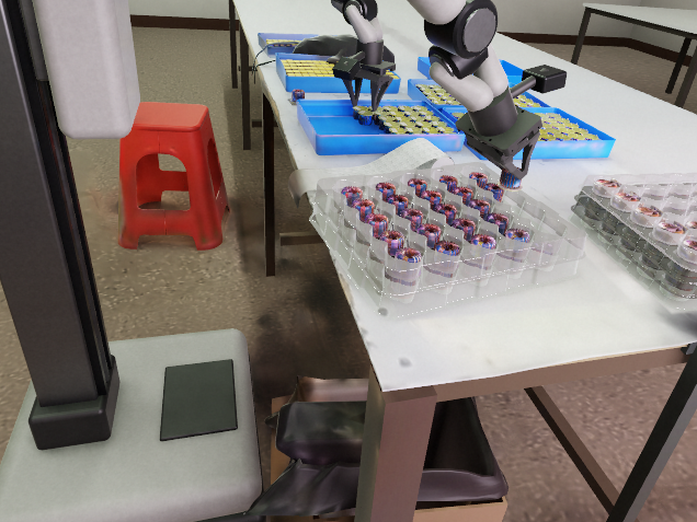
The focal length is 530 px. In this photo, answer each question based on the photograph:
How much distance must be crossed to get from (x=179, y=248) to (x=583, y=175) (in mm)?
1487

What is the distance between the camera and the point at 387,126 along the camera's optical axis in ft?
3.560

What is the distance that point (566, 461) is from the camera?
4.365 ft

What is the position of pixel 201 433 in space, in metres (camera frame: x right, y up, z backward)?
(-0.293, -0.343, -1.086)

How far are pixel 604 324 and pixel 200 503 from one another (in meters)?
0.771

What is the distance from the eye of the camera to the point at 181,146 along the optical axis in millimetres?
1823

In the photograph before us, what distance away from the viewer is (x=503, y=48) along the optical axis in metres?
2.091

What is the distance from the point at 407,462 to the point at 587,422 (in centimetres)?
104.8

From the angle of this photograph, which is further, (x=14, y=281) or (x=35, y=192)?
(x=14, y=281)

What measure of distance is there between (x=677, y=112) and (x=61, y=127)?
61.12 inches

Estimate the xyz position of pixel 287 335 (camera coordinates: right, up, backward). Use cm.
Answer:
(-18.5, -22.6, -164.6)

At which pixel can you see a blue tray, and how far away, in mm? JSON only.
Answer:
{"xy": [596, 149], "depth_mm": 1076}

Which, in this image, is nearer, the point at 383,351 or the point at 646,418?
the point at 383,351

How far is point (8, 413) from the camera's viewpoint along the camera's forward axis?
134.9 centimetres

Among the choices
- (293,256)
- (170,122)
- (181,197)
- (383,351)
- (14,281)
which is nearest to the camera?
(383,351)

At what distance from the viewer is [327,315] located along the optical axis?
1.736 meters

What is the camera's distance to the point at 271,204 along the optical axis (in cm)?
173.6

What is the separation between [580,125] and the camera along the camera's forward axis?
117.7cm

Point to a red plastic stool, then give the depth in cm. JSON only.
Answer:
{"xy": [170, 132], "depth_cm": 180.0}
